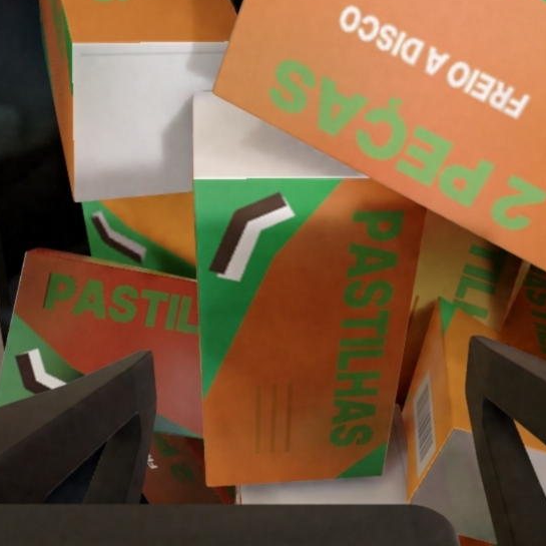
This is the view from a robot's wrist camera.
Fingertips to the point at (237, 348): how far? around 29 mm
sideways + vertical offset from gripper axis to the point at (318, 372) right by 2 mm, down by 17 mm
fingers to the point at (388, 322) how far around 31 mm
